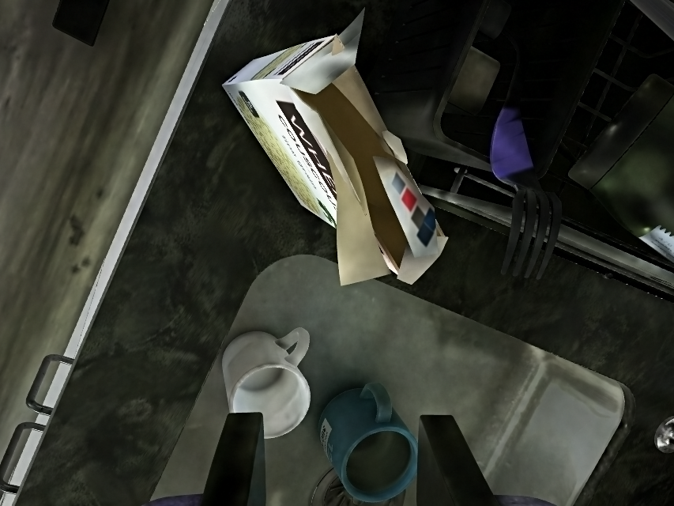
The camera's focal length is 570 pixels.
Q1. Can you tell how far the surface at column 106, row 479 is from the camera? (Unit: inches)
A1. 15.8 in.

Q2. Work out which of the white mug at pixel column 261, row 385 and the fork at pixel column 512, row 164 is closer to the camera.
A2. The fork.

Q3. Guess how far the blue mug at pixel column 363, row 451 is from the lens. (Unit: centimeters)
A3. 62.1 cm.

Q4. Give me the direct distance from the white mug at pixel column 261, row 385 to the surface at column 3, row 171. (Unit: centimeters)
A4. 78.5 cm.

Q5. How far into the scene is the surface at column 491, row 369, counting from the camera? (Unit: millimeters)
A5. 665 mm.

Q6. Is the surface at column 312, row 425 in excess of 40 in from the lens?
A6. Nope.

